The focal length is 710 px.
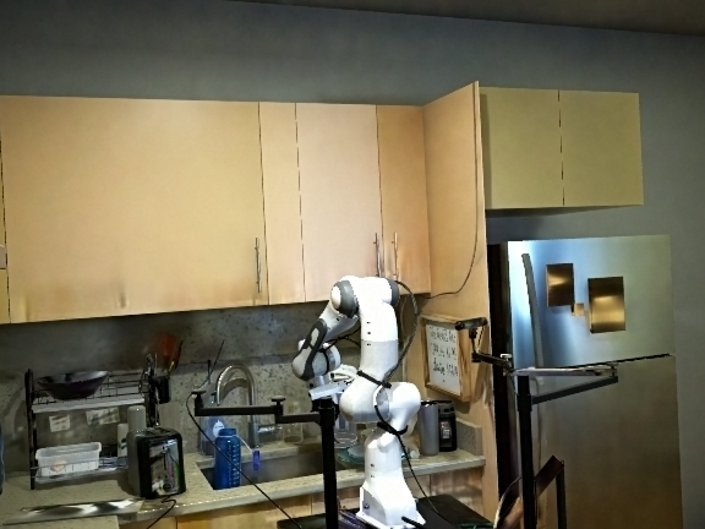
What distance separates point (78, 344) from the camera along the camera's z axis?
2.644 metres

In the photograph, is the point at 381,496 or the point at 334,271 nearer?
the point at 381,496

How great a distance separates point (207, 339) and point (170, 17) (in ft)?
4.270

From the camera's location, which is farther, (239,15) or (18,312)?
(239,15)

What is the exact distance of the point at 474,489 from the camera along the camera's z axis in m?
2.623

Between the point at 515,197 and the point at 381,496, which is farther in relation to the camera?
the point at 515,197

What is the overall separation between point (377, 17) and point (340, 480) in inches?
78.07

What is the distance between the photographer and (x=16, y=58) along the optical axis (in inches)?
101.80

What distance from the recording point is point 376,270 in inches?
111.18

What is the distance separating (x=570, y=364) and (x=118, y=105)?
1.854 m

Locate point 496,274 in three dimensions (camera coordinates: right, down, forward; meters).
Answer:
(0.514, 0.037, 2.564)

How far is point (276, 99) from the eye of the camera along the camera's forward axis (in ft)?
9.746

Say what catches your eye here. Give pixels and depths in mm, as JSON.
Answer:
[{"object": "black toaster", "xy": [163, 457], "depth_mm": 2262}, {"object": "clear container", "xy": [80, 453], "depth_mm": 2420}, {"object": "wooden framed sign", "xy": [454, 374], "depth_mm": 2737}, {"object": "shiny flat slab", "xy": [31, 514], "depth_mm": 2125}, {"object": "dish rack", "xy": [107, 398], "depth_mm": 2546}, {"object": "dark purple bowl", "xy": [81, 386], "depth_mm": 2428}]

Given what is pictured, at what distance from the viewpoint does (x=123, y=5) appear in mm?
2735

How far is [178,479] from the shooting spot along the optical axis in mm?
2286

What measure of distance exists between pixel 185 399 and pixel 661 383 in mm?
1846

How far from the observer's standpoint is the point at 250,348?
289.9 cm

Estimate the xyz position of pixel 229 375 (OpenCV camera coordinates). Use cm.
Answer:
(-50.2, 45.2, 286.4)
